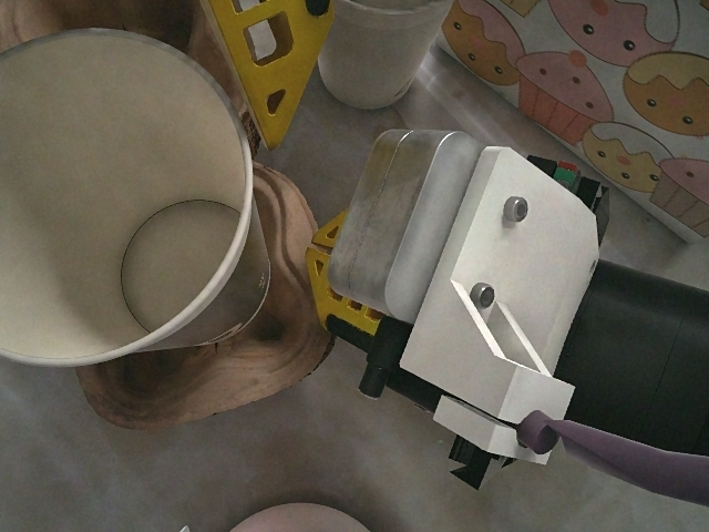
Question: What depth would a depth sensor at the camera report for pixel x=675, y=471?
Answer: About 8.7 centimeters

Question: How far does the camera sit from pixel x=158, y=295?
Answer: About 24.7 centimeters

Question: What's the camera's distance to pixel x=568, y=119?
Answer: About 35.6 centimeters

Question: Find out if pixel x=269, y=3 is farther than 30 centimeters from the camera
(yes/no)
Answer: No

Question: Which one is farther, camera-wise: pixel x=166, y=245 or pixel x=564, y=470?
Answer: Pixel x=564, y=470

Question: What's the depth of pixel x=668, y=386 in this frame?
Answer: About 15.9 centimeters

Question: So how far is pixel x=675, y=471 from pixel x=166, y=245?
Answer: About 20.9 centimeters

